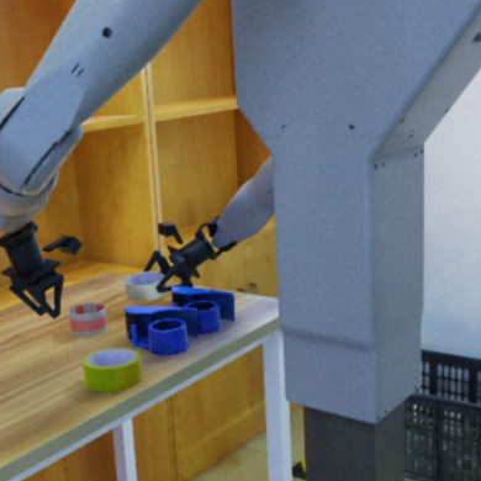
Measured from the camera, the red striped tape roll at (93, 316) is 5 ft away.
